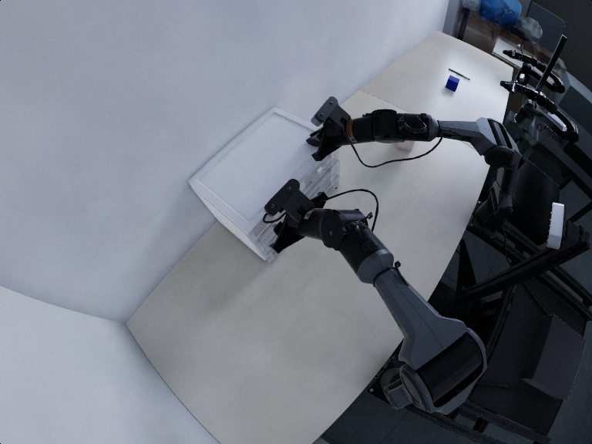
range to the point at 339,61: 0.832 m
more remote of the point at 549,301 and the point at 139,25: the point at 549,301
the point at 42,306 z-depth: 0.379 m
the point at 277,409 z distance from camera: 0.568 m
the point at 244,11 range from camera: 0.435 m
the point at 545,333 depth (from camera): 0.483 m
